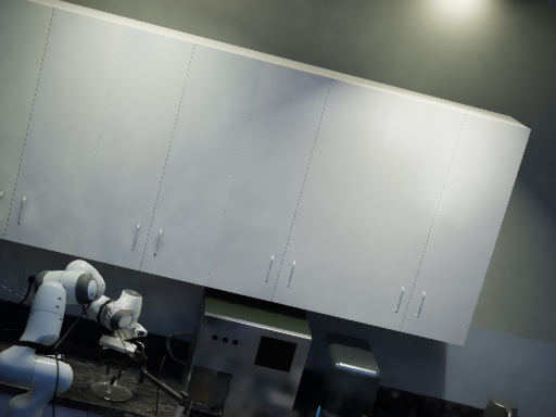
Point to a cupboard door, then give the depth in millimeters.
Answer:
[160,85], 4430 millimeters

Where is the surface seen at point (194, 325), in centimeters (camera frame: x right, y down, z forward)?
(-34.2, 48.0, 484.5)

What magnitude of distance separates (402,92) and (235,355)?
3.994 feet

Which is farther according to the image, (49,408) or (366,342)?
(366,342)

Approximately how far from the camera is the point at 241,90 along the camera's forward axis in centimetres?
445.2

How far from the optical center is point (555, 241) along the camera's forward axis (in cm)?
500.3

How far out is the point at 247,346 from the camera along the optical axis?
4479mm

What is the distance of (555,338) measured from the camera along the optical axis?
16.753 feet

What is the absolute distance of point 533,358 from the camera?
512.3 cm

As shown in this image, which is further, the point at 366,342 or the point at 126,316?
the point at 366,342

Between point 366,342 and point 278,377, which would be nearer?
point 278,377

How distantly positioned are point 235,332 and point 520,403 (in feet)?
4.81

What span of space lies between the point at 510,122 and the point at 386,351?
114.4 centimetres

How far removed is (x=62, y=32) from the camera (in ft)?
14.31

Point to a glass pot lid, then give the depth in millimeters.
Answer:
(109, 389), 4495 millimeters

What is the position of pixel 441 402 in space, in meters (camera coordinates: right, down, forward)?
(0.711, 0.843, 5.126)

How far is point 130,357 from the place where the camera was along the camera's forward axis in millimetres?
4338

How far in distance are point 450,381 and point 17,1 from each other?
241.5 cm

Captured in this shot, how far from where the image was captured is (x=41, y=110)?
4427 mm

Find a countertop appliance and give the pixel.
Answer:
(346,375)
